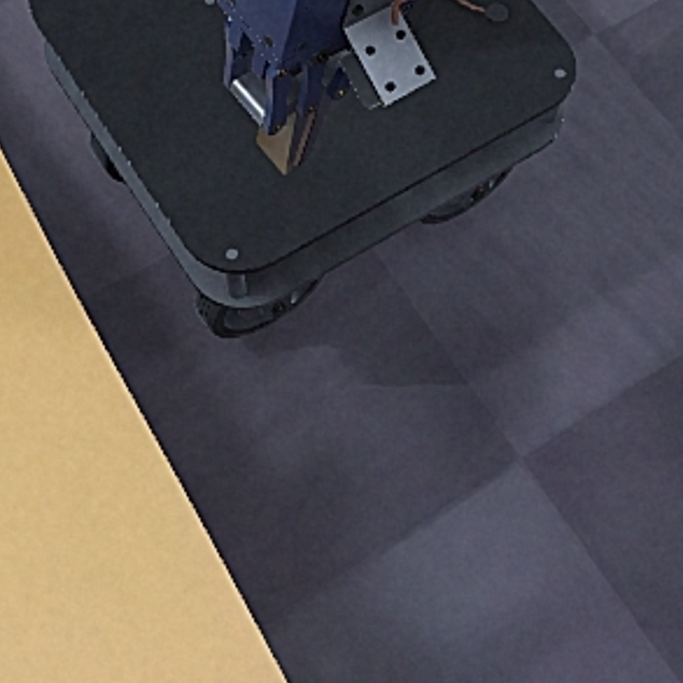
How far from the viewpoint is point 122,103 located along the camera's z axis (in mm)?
1496

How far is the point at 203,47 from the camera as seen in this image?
1528mm

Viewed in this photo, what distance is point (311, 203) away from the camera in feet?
4.752

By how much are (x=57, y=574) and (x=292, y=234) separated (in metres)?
0.769

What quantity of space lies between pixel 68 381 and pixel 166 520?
0.325 ft

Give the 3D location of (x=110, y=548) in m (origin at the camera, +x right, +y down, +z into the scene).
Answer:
(-0.120, 0.108, 0.714)

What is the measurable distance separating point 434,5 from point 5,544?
3.375 ft

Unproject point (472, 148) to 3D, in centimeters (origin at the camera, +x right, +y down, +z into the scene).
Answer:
(15.0, -22.3, 147.9)

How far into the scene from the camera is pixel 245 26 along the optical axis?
49.7 centimetres

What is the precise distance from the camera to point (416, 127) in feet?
4.886

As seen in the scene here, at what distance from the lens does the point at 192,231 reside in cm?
143.3

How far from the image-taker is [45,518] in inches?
28.33

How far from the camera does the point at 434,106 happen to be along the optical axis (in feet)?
4.925

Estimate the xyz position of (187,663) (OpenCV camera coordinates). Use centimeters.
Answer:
(-7.7, 16.3, 69.2)

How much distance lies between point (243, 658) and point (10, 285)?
25.3 centimetres

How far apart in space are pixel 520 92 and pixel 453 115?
8.9 centimetres

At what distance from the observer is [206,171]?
1.463m
